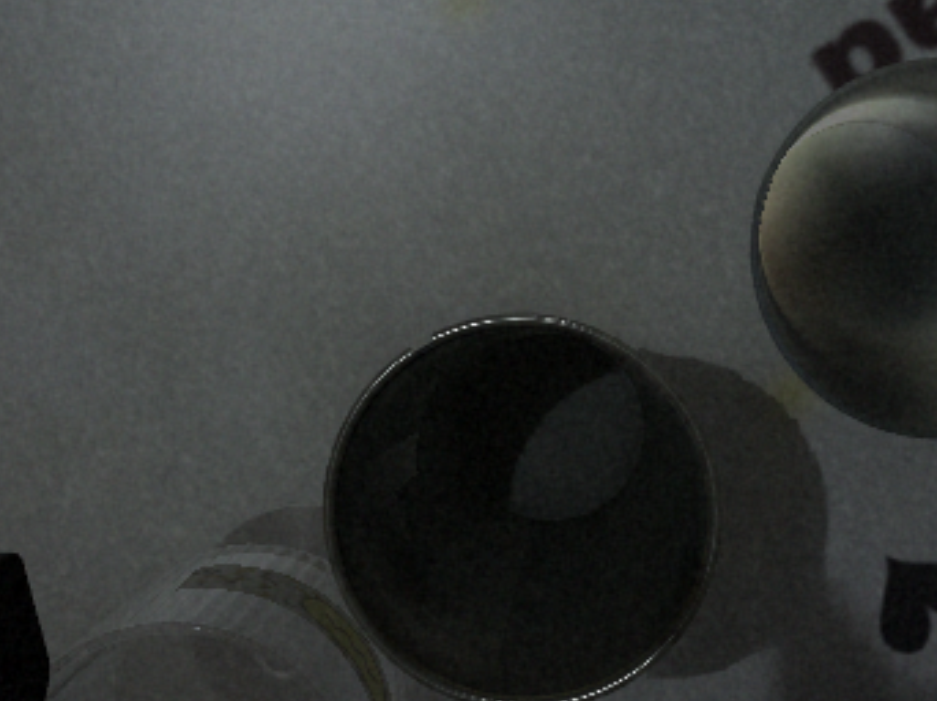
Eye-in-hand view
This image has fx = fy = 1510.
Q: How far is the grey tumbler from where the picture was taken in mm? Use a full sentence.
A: The camera is separated from the grey tumbler by 400 millimetres.
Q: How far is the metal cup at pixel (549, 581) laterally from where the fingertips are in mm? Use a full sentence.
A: The TCP must translate sideways to align with the metal cup, by 22 millimetres left.
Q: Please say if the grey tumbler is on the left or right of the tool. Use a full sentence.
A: Relative to the gripper, the grey tumbler is on the right.
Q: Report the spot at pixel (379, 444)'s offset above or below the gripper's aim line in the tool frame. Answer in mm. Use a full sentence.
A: The TCP, moving up or down in gripper coordinates to center on the spot at pixel (379, 444), needs to go 117 millimetres down.
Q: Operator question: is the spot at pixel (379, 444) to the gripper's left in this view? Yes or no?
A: Yes.
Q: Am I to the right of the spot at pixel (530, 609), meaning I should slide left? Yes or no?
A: Yes.
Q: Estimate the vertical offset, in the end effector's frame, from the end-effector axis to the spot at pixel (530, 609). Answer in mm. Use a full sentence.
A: The up/down offset of the spot at pixel (530, 609) from the tool axis, in the gripper's own frame, is 161 millimetres down.
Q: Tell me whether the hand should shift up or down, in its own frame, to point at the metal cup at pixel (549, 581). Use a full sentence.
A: For pointing at the metal cup at pixel (549, 581), the required vertical shift in gripper coordinates is down.
